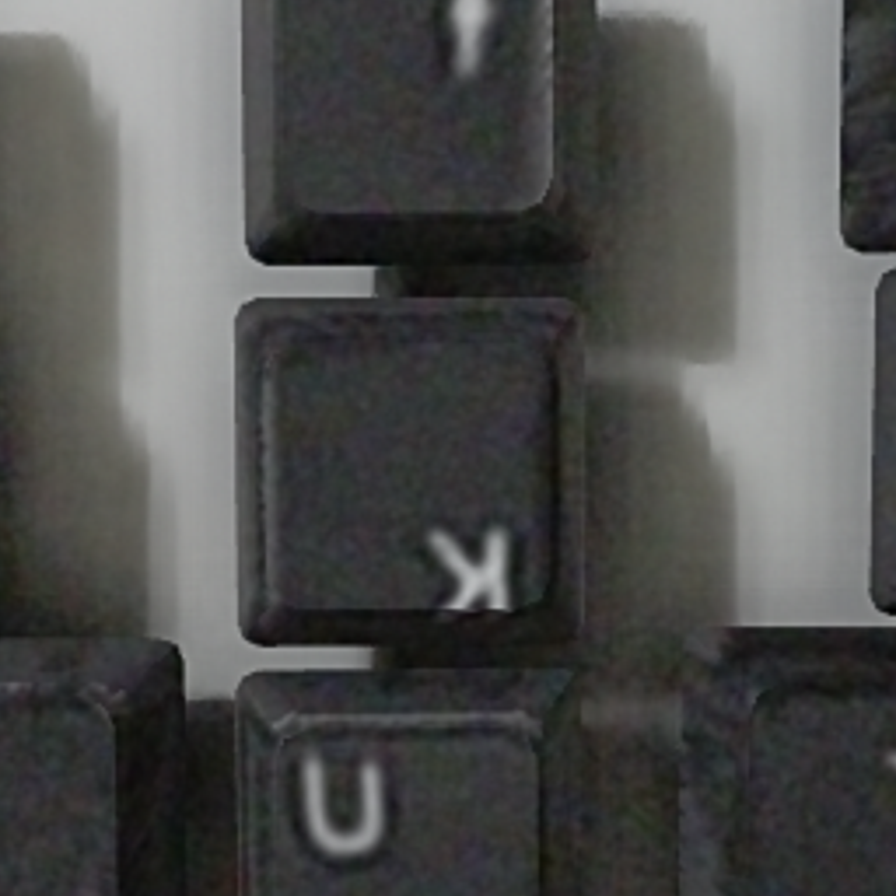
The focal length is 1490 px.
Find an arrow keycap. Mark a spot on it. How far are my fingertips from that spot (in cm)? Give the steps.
Where the fingertips would meet: at (434, 756), depth ~ 8.7 cm
Arrow keycap: at (474, 120), depth ~ 7.1 cm
Ahead = object depth - fingertip depth = 7.1 - 8.7 = -1.6 cm
Right of the fingertips ~ 0.2 cm
Down from the fingertips ~ -3.3 cm
Total distance = sqrt(ahead**2 + right**2 + down**2) = sqrt((-1.6)**2 + 0.2**2 + (-3.3)**2) = 3.7 cm
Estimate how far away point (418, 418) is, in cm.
7.2
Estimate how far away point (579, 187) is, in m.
0.074
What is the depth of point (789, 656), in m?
0.075
